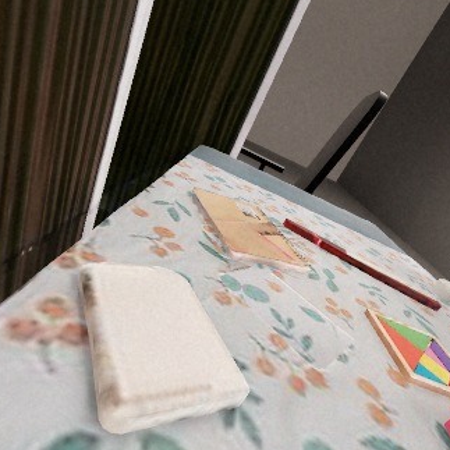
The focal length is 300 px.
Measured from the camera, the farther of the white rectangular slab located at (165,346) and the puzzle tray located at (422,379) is the puzzle tray.
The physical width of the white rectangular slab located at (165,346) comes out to 9.5 centimeters.
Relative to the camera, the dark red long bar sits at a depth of 58.5 centimeters.
